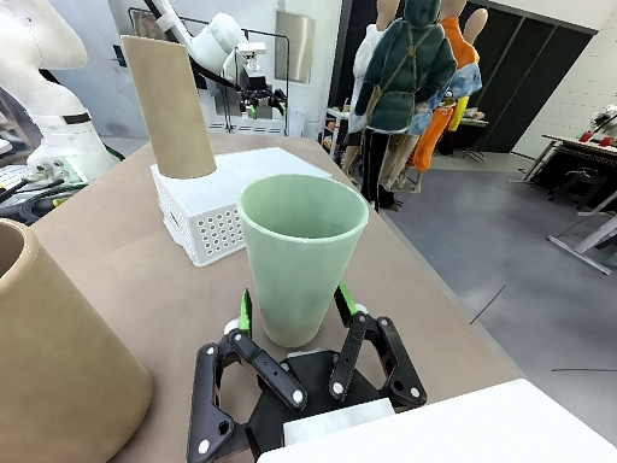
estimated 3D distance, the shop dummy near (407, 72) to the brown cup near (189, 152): 70.7 inches.
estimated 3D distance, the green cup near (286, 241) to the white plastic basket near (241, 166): 12.7 inches.
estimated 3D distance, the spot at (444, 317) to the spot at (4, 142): 55.4 inches.
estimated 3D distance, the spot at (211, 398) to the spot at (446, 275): 73.7 inches.
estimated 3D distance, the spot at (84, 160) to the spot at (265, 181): 31.2 inches.
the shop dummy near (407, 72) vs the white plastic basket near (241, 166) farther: The shop dummy.
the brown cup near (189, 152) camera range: 11.5 inches.
